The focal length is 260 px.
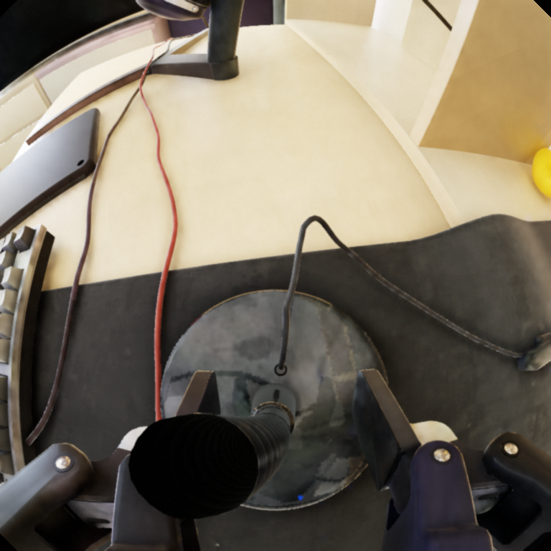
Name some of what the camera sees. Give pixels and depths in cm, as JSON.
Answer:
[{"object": "dark cable", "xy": [67, 328], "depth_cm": 14.4}, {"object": "dark flat tablet", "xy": [57, 162], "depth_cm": 21.4}, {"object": "red cable", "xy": [158, 311], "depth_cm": 15.0}]

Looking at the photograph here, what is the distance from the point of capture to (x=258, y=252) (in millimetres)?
176

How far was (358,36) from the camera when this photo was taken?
383mm

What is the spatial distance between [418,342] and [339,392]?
0.07m

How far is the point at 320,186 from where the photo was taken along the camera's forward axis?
0.659 ft

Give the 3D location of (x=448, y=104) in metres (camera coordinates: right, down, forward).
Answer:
(0.150, -0.148, 0.155)

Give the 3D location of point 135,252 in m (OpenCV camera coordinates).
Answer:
(-0.106, -0.018, 0.177)

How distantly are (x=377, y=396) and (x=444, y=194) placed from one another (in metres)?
0.20

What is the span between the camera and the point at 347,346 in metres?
0.12

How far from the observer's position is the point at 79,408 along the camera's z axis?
125 mm

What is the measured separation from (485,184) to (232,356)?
274 millimetres

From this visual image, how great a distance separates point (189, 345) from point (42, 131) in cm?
48.8

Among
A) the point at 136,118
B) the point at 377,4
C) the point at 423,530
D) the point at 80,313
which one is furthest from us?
the point at 377,4

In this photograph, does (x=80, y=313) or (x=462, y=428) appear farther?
(x=80, y=313)

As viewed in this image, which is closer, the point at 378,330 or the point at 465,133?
the point at 378,330

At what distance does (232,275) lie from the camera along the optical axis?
16.5 cm

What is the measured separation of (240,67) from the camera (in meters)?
0.31

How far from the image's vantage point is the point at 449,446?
39 mm
